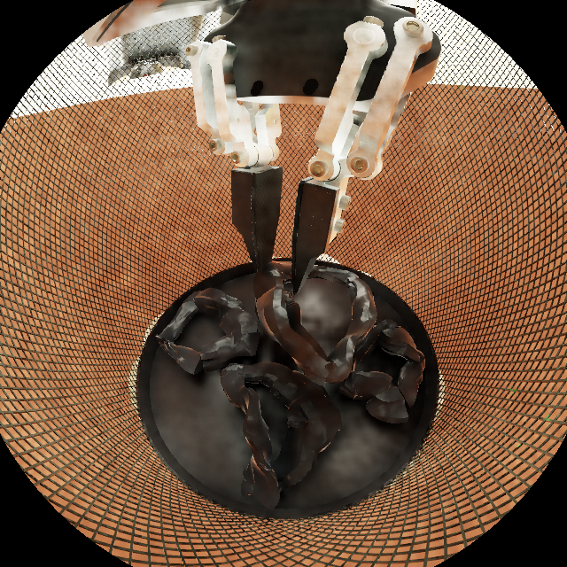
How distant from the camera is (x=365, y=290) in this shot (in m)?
0.111

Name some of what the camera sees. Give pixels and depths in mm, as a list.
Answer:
- trash bin (498, 323): 56 mm

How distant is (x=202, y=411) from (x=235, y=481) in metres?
0.040

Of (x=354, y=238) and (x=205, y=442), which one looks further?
(x=354, y=238)

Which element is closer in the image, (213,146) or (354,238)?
(213,146)

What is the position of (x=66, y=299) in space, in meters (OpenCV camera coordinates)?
(-0.090, 0.006, 0.060)

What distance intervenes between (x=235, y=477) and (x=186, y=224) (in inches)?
6.05

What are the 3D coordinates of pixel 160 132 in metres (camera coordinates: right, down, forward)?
(-0.077, -0.095, 0.102)

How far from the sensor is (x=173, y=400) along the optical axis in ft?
0.325

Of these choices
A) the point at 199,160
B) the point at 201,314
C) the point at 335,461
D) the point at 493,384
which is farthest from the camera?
the point at 201,314

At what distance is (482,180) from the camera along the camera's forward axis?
66mm

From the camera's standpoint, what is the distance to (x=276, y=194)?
0.097 meters

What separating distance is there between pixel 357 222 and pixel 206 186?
0.112 m

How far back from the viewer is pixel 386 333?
11.2cm

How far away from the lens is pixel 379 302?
0.153 metres

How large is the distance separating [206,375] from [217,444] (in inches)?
1.61

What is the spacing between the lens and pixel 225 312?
137 mm

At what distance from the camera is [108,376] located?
0.073 meters
